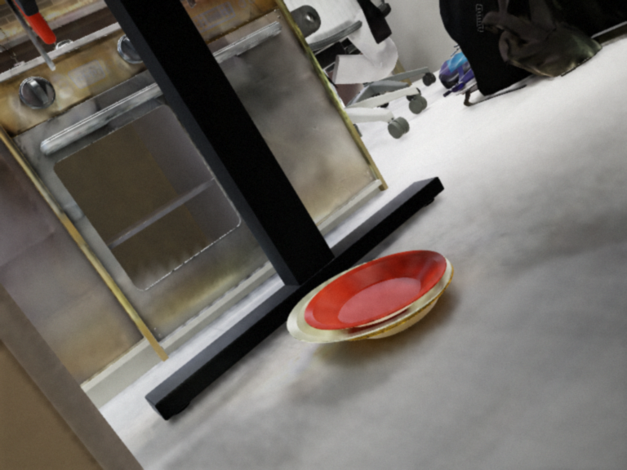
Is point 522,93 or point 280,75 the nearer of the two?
point 280,75

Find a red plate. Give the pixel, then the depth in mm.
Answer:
(380,299), 662 mm

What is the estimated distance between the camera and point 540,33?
1.402 metres

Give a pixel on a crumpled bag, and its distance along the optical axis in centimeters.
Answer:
[549,50], 137.7 centimeters

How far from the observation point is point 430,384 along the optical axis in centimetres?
49.8

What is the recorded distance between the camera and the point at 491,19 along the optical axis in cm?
149.2

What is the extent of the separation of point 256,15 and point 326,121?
26.7 centimetres

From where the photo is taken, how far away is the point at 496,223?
750 millimetres

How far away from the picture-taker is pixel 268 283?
111.6 centimetres

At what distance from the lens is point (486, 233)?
737mm

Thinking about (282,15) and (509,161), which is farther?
(282,15)

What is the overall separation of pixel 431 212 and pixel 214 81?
419mm

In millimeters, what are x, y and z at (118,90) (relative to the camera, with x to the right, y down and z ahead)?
(-358, -267, 1019)

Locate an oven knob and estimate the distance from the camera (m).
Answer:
[39, 95], 0.929 m

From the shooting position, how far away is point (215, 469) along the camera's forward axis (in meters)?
0.570

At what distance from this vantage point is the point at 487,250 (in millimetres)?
686

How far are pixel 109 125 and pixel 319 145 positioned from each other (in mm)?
438

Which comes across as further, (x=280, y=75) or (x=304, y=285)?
(x=280, y=75)

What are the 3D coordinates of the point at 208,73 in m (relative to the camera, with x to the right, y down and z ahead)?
(-0.151, -0.233, 0.798)

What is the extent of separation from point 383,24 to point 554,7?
22.98 inches
